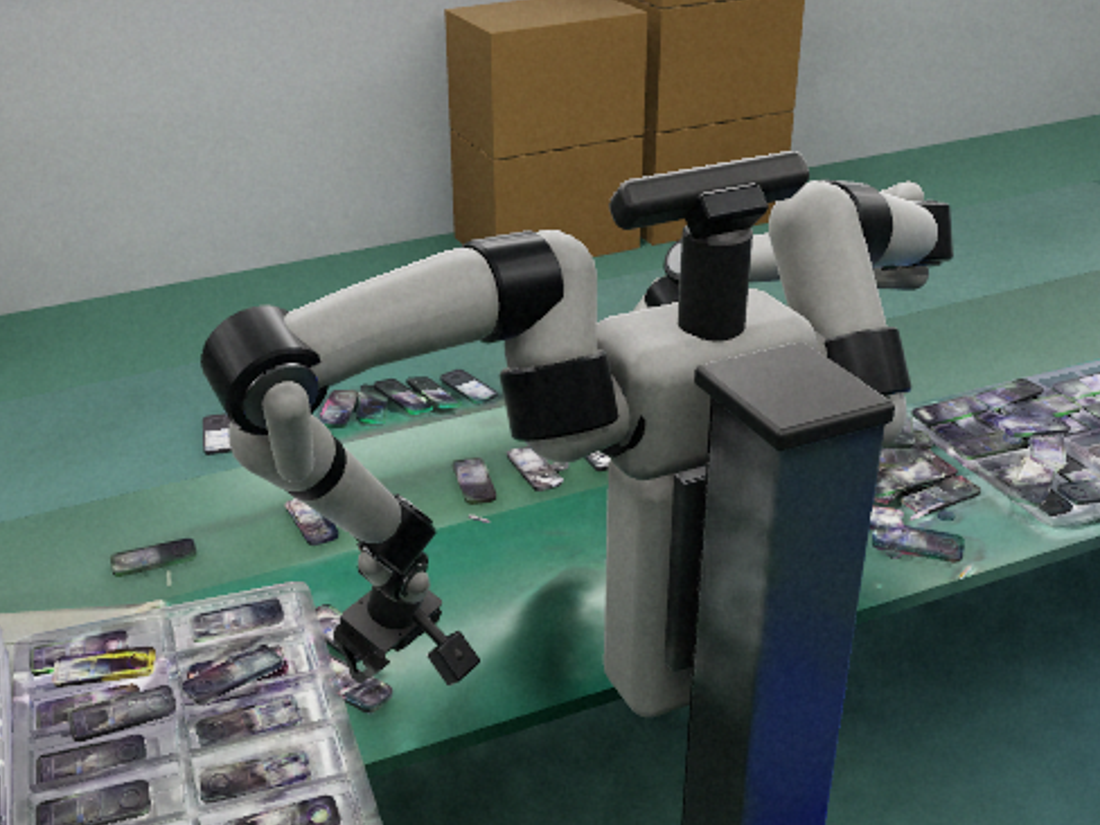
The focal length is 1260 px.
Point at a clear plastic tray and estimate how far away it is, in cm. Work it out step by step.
Pixel: (312, 672)
Edges: (11, 788), (344, 704)
Apparent span = sqrt((344 - 11)^2 + (788 - 704)^2) = 343 px
Actual span ≈ 34.9 cm
Distance = focal length * actual span / apparent span = 1260 * 34.9 / 343 = 128.2 cm
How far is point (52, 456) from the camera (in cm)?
195.5
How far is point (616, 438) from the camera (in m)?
1.11
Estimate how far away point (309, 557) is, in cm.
169.6
